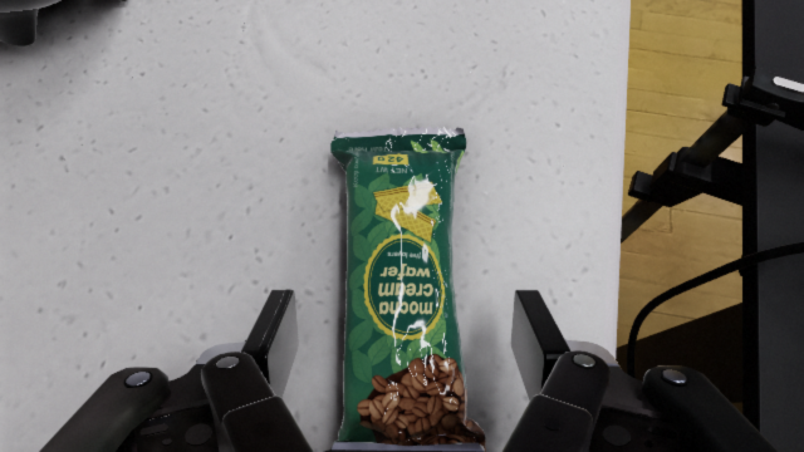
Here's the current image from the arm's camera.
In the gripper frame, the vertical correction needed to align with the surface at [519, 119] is 2 in up.
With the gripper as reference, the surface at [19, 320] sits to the left.
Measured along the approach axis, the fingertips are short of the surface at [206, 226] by 2 in.
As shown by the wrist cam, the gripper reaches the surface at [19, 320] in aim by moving down.
